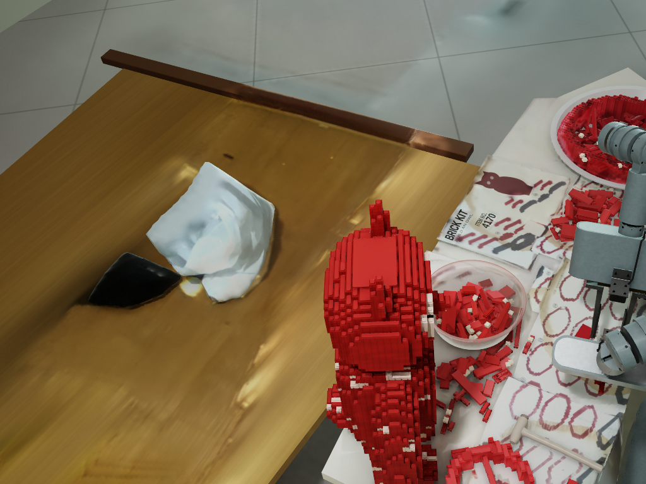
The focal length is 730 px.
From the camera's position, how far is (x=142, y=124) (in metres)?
2.486

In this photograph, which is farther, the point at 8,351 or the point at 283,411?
the point at 8,351

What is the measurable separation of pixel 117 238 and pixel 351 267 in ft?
4.585

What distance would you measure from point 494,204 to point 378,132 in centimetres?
79.1

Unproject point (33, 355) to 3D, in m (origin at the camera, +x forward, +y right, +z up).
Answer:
(1.884, -0.748, -0.293)

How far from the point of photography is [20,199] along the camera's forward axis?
7.561 feet

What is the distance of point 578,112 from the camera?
1657 mm

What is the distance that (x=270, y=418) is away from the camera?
1674 mm

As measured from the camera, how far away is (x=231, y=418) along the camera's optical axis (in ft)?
5.536

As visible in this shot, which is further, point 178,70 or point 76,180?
point 178,70

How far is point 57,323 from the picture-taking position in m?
1.944

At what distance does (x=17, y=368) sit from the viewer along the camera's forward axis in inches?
73.24

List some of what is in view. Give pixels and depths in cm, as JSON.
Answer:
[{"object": "white plastic bag", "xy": [218, 236], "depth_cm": 187.3}, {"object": "white instruction sheet", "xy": [487, 209], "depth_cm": 157.4}, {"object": "large red brick model", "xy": [380, 285], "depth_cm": 81.0}]

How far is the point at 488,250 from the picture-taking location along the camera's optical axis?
1.491m

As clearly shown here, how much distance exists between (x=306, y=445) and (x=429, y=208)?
0.772m

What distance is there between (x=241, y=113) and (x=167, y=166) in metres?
0.326

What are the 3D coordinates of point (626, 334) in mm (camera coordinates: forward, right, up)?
(902, 375, -114)
